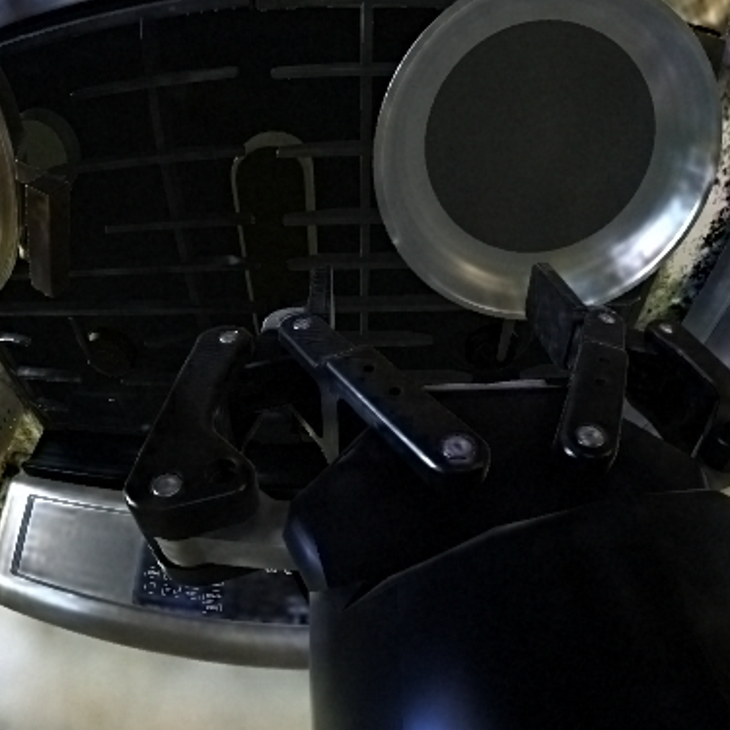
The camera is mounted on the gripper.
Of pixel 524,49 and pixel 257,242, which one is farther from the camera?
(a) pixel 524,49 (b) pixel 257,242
b
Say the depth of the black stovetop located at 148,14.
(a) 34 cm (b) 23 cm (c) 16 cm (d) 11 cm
b
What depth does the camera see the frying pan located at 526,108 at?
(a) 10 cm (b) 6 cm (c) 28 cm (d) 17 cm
c
